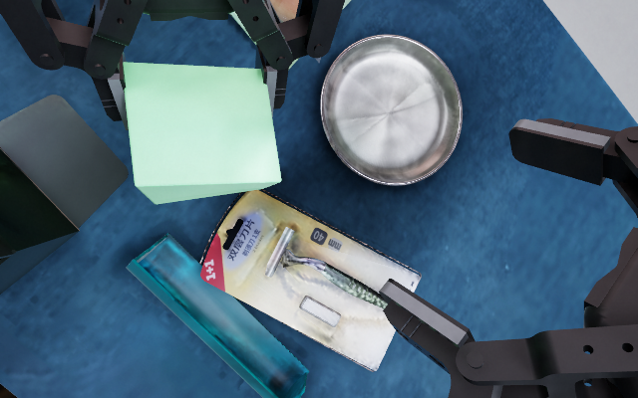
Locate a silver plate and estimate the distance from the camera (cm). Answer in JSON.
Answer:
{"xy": [375, 92], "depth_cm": 38.3}

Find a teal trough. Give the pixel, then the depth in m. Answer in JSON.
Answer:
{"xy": [221, 314], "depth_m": 0.348}

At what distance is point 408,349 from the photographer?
387 millimetres

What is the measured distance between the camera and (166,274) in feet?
1.10

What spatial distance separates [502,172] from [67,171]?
39.6 cm

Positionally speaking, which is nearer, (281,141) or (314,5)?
(314,5)

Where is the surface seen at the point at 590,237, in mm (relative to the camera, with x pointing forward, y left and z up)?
(435, -289, -41)

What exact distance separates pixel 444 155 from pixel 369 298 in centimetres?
15.1

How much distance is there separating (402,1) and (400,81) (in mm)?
78

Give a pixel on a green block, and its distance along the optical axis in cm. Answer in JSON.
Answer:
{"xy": [221, 115], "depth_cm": 20.2}

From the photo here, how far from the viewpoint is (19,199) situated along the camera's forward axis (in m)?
0.29

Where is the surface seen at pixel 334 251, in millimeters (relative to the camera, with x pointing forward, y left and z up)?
(365, -14, -47)

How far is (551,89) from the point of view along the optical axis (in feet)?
1.41

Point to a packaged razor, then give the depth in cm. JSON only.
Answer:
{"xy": [344, 306], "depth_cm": 36.5}

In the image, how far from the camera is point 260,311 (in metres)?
0.36

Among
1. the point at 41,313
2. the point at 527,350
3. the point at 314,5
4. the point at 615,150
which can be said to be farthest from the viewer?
the point at 41,313

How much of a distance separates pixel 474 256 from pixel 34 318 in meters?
0.39

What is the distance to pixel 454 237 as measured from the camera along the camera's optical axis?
0.40 meters

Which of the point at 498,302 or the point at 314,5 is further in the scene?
the point at 498,302

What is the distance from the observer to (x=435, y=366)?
1.288 ft

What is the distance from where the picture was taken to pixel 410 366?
0.39 meters
